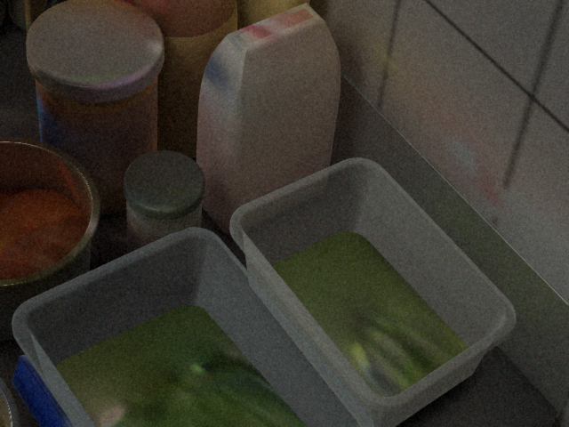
Let me know whether the small cylindrical container at pixel (x=163, y=202) is farther from the camera than 200 centimetres. Write 1 for yes and 0 for no. 0
What's the spatial distance between point (x=165, y=334) and the small cylindrical container at pixel (x=163, y=202)? Roughly is fine. Spell it out. Eleven centimetres.
Report the depth value at point (x=165, y=334). Roughly is fine. Spell it out. One hundred five centimetres.
How far would I have to move to get from point (x=53, y=13) to point (x=540, y=220) in a straight line? Roughly is fine. Spell it out. Forty-three centimetres.
Compared with point (x=540, y=220), is point (x=4, y=5) closer to the camera? Write 1 for yes and 0 for no. 0
How far into the scene is point (x=52, y=79), counting from the camera? Roughly is fine. Spell it out. One hundred four centimetres.
How much distance separates the camera from point (x=53, y=13)? Roughly is fine. Spell it out. One hundred nine centimetres.
Depth reading at point (x=114, y=52)? Roughly is fine. Spell it out. One hundred six centimetres.
